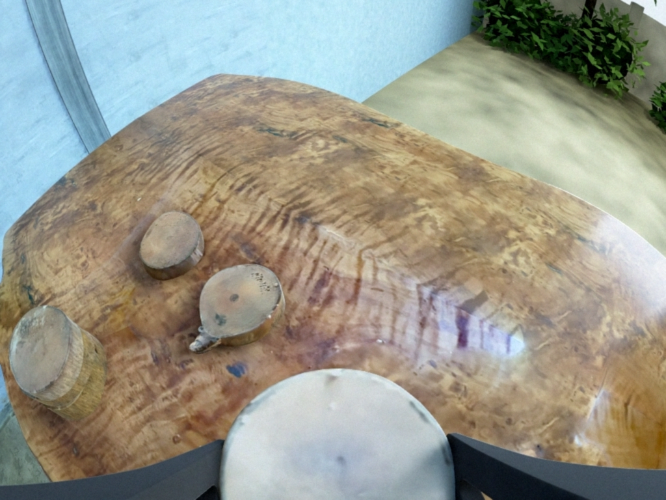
Question: Please estimate how far the wood slice seen at column 37, row 348 lies ahead of the gripper tips along its pointing axis. (in centimetres)
Answer: 8

Question: In image terms, is the wood slice seen at column 37, row 348 left of the end effector? (Y/N)
Answer: Y.

